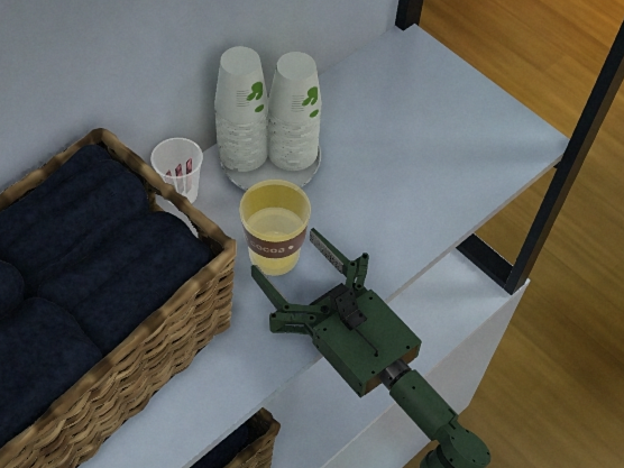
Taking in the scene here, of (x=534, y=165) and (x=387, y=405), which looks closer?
(x=534, y=165)

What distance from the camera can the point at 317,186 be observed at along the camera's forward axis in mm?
1274

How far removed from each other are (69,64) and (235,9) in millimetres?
245

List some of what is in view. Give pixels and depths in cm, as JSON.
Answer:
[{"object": "wicker basket", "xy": [244, 467], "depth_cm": 130.0}, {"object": "yellow cup", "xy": [275, 212], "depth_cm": 118.1}, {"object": "towel", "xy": [58, 204], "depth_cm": 100.6}, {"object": "white paper cup stacks", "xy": [242, 86], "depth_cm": 114.4}]

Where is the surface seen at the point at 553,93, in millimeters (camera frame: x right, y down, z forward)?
(734, -425, 2753)

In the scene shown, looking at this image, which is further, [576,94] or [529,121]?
[576,94]

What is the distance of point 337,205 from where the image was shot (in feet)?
4.13

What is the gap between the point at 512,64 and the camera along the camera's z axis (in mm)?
2813

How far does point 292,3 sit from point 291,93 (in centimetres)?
14.6

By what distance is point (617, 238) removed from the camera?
2.47m

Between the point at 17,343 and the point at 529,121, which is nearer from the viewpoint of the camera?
the point at 17,343

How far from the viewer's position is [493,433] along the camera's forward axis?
84.16 inches

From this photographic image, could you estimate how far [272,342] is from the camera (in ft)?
3.73

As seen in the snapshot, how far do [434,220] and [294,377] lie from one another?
0.30m

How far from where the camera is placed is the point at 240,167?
126.9 cm

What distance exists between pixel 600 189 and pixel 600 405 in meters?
0.67

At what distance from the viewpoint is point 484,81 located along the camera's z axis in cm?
140.1

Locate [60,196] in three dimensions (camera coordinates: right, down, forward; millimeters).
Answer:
(-281, -41, 1007)
